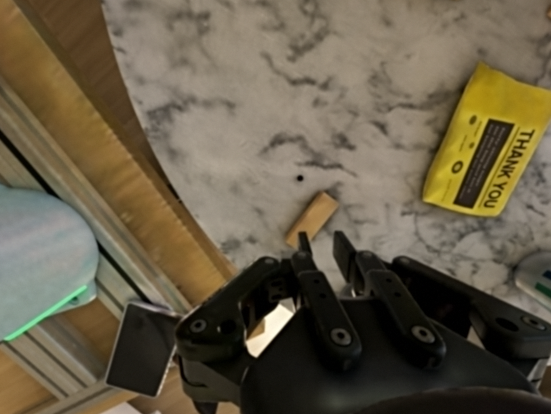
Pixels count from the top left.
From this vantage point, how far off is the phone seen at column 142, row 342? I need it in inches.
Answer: ~12.5 in
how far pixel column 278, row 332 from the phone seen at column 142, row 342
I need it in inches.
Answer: ~13.3 in
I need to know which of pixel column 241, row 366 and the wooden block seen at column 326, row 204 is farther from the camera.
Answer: The wooden block seen at column 326, row 204
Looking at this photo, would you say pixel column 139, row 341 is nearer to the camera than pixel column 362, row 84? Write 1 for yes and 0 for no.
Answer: 0
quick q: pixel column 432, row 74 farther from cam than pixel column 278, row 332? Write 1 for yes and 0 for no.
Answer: 1
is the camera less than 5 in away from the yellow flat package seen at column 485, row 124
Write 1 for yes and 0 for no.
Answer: 0
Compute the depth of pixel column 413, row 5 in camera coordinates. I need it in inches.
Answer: ~8.0 in
